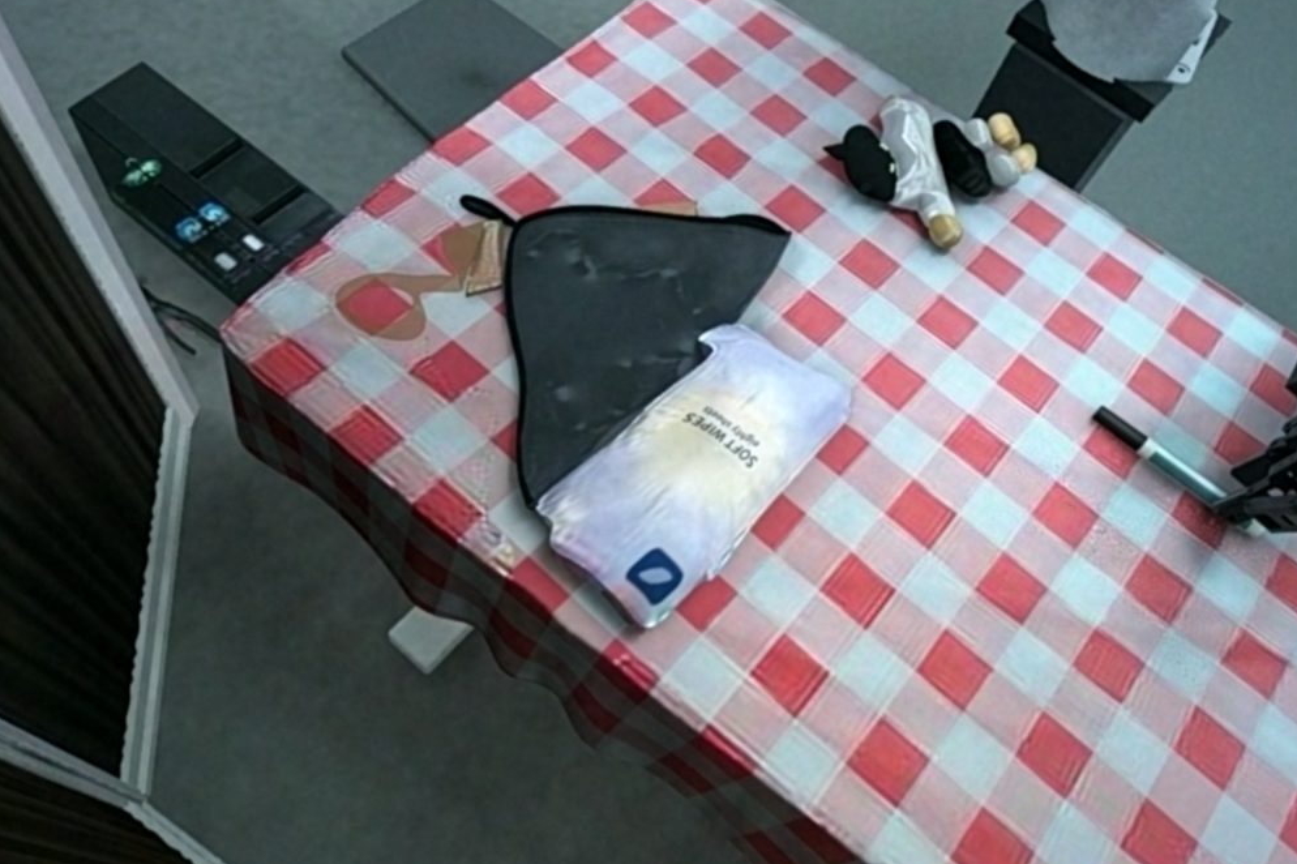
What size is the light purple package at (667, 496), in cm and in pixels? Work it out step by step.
Physical size ≈ 21.7 cm
Endpoints: (583, 582), (800, 362)
Size in pixels = √((800 − 583)² + (582 − 362)²) = 309 px
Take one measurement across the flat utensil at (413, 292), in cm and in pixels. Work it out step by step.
Physical size ≈ 13.1 cm
Endpoints: (352, 325), (503, 246)
Size in pixels = √((503 − 352)² + (325 − 246)²) = 170 px
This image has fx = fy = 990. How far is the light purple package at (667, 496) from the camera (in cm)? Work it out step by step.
Depth = focal length × physical size ÷ size in pixels = 990 × 21.7 ÷ 309 = 69.5 cm
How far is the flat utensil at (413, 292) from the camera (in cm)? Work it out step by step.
Depth = focal length × physical size ÷ size in pixels = 990 × 13.1 ÷ 170 = 76.3 cm
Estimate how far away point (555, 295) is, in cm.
77.1
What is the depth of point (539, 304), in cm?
76.5
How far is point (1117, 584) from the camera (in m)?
0.730
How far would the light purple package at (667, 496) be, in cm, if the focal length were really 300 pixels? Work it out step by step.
Depth = focal length × physical size ÷ size in pixels = 300 × 21.7 ÷ 309 = 21.1 cm
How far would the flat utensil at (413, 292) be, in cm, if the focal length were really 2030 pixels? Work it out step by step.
Depth = focal length × physical size ÷ size in pixels = 2030 × 13.1 ÷ 170 = 156.4 cm
